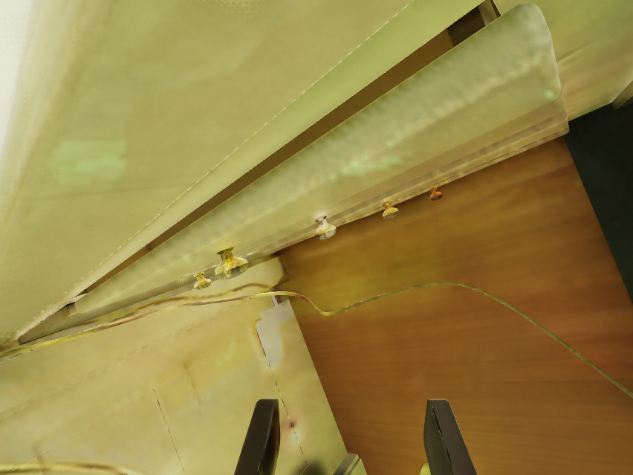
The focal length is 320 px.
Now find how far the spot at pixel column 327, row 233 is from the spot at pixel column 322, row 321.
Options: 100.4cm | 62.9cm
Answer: 100.4cm
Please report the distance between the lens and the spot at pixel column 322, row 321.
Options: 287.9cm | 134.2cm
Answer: 134.2cm
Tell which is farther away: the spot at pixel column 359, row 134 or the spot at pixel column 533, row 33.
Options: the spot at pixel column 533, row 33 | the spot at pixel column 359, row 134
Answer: the spot at pixel column 359, row 134
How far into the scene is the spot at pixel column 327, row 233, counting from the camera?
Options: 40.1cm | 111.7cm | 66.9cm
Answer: 40.1cm
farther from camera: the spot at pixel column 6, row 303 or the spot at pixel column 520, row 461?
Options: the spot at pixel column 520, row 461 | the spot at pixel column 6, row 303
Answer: the spot at pixel column 520, row 461
